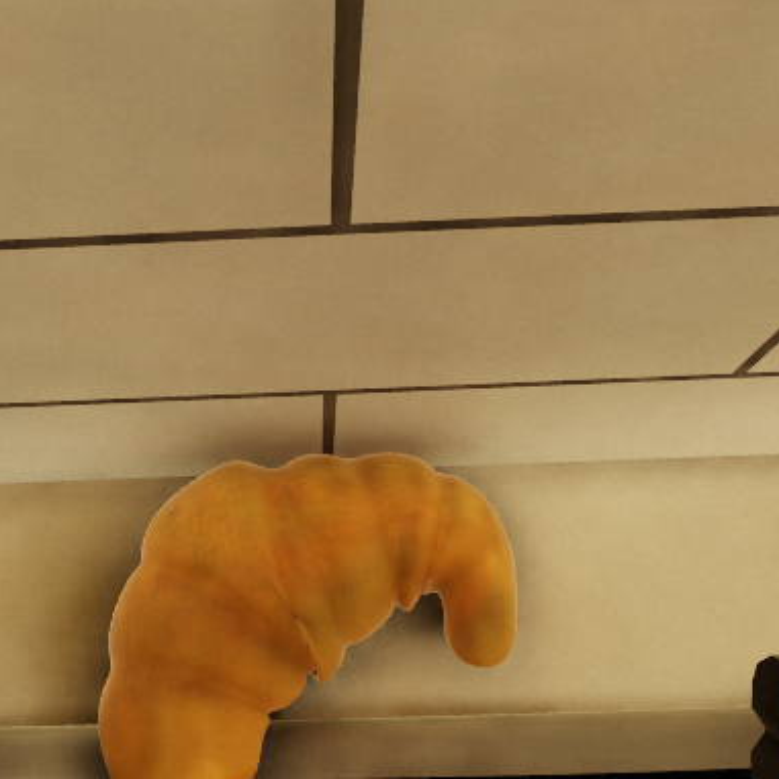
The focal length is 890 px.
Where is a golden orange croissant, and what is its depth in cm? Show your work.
Location: (287, 553)
Edge pixels: (112, 620), (516, 610)
Apparent size = √((516 - 112)² + (620 - 610)²) = 404 px
Physical size ≈ 5.5 cm
Distance from the camera = focal length · physical size / apparent size = 890 · 5.5 / 404 = 12.1 cm
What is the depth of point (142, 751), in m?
0.109
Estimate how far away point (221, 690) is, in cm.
11.2
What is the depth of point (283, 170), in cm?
6.8
